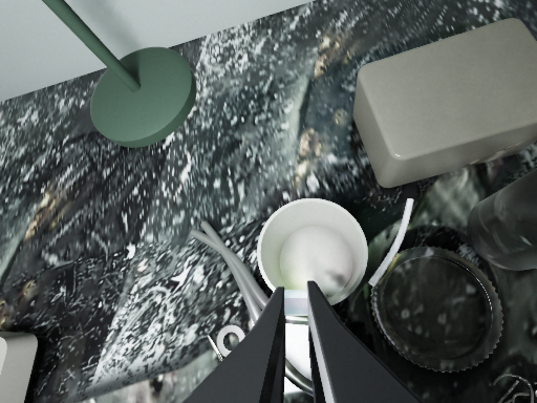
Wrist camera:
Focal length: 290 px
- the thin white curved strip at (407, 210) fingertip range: 12.7 centimeters.
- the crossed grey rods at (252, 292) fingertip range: 9.5 centimeters.
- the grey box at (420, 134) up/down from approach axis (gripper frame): 4.4 centimeters up.
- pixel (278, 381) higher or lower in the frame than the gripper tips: Lower.
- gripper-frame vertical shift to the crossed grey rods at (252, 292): 6.3 centimeters down.
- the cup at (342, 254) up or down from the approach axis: Down.
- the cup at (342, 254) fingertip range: 10.1 centimeters.
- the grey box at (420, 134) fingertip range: 12.4 centimeters.
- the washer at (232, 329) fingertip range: 11.2 centimeters.
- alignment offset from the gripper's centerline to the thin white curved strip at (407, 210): 7.9 centimeters right and 1.1 centimeters down.
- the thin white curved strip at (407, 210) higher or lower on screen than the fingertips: Higher.
